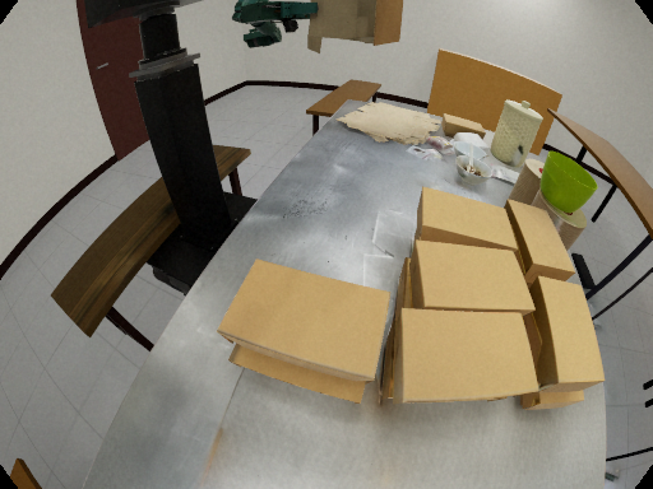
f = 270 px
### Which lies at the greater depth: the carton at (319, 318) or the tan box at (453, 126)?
The tan box

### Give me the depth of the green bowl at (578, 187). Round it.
Roughly 31cm

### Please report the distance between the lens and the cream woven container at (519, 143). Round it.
Roughly 63cm

